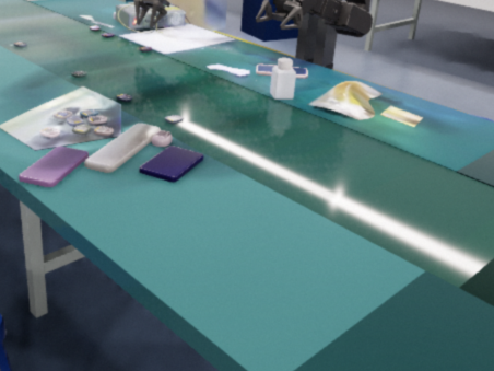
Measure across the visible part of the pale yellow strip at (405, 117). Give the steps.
Real size ≈ 9.9 cm
Edges: (385, 110), (419, 122)
Apparent size = √((419 − 385)² + (122 − 110)²) = 36 px
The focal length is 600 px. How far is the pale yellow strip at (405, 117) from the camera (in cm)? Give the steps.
Distance from the camera = focal length × real size ÷ apparent size = 600 × 9.9 ÷ 36 = 165.0 cm
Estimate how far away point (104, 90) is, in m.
1.648
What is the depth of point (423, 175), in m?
1.295
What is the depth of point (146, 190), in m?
1.139
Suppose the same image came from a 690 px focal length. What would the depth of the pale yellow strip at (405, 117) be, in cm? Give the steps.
Distance from the camera = focal length × real size ÷ apparent size = 690 × 9.9 ÷ 36 = 189.8 cm
